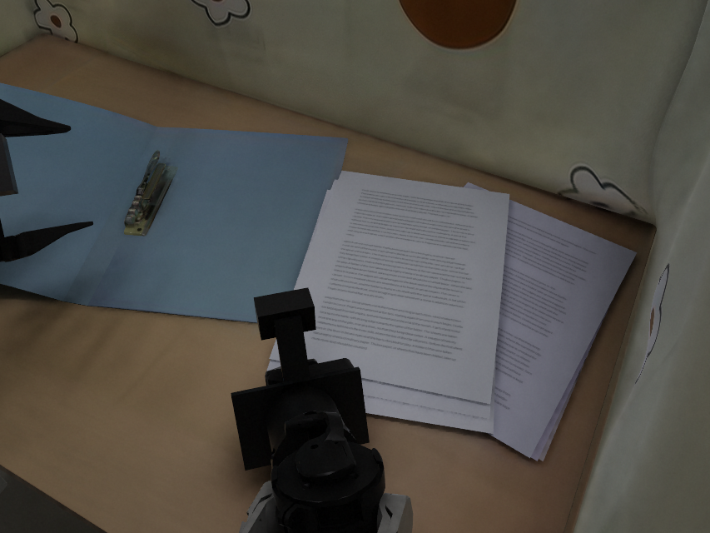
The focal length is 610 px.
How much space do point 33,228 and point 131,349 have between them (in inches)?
8.13

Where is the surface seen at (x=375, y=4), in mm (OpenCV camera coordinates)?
(23, -297, 698)

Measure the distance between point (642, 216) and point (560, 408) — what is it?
305mm

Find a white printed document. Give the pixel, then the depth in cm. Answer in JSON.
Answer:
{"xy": [402, 259], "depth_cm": 67.0}

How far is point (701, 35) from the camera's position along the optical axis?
52.5cm

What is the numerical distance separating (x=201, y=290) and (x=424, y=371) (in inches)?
9.92

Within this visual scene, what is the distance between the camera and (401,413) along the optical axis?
0.558 meters

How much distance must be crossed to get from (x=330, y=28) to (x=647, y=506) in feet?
2.108

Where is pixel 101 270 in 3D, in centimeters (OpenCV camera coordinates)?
(-28.2, 0.4, 66.8)

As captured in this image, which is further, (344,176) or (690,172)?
(344,176)

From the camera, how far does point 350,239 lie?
692mm

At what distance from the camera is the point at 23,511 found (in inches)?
47.55

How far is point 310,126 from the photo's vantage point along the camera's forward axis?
86.4cm

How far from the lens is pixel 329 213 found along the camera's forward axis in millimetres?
724

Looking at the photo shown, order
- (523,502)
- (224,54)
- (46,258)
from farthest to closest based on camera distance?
1. (224,54)
2. (46,258)
3. (523,502)

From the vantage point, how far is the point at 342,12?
733 millimetres

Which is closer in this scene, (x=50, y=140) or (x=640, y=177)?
(x=640, y=177)

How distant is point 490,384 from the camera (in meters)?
0.570
